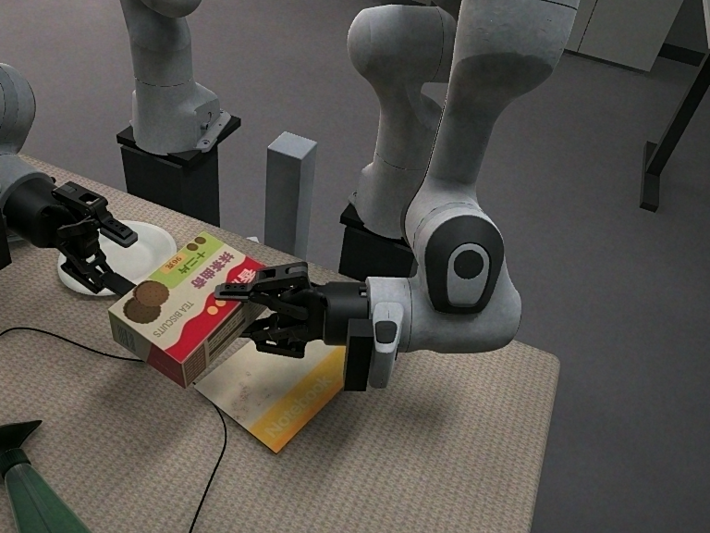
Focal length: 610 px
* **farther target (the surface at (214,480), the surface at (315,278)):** the surface at (315,278)
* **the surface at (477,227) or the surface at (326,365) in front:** the surface at (477,227)
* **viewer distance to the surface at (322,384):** 33.5 inches
